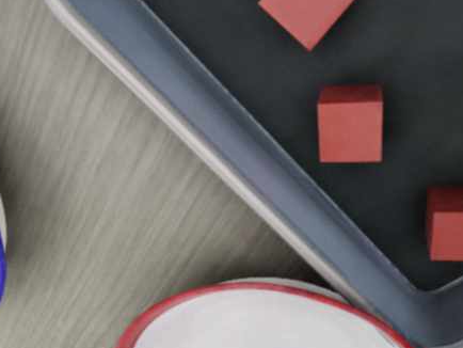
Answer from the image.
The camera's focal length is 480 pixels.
<question>To grasp the red block near (355,142), what opening width is needed?</question>
<answer>1.9 centimetres</answer>
<question>Tell me the distance from the viewpoint to the red block near (355,142).</question>
<answer>14.9 centimetres</answer>
